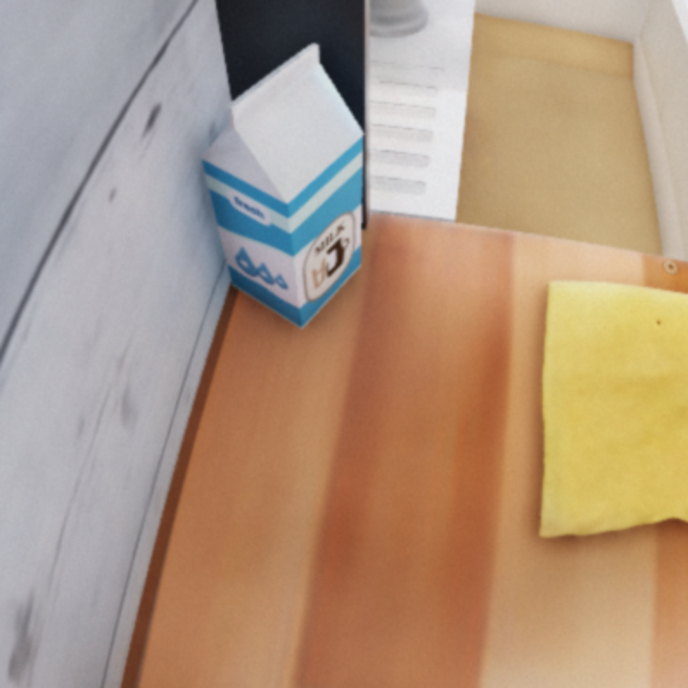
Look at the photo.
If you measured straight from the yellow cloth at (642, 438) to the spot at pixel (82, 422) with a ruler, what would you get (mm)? about 192 mm
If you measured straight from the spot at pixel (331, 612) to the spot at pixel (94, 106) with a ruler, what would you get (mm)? about 168 mm
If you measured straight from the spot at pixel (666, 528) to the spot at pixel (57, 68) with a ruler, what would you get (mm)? about 238 mm
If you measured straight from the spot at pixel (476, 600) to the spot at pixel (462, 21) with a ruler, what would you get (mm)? about 337 mm
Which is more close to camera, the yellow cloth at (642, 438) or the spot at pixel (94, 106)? the spot at pixel (94, 106)
